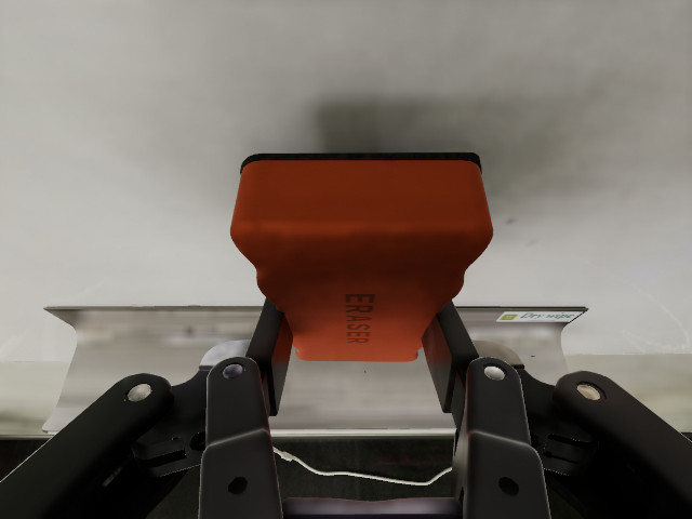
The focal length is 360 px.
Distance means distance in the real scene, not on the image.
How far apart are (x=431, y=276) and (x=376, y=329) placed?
4.2 cm

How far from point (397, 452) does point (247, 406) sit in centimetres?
108.5

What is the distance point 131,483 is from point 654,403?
797 millimetres

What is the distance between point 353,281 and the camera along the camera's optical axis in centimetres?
9.0

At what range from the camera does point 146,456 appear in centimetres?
7.9

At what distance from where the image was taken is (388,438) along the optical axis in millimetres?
1023

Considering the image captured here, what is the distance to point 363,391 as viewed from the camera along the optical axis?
0.702 ft

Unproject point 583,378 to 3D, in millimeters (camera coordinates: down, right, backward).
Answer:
(27, 53, -80)

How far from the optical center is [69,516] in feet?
0.199

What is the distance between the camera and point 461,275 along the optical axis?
0.285 feet

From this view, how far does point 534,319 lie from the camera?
8.53 inches

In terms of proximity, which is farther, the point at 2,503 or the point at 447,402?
the point at 447,402

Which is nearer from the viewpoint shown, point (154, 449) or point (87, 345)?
point (154, 449)

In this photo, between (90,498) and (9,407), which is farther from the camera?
(9,407)

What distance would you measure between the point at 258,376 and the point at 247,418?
1.2cm

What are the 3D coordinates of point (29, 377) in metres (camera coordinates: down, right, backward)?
(0.148, -0.396, -0.448)

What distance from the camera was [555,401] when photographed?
8.0 centimetres
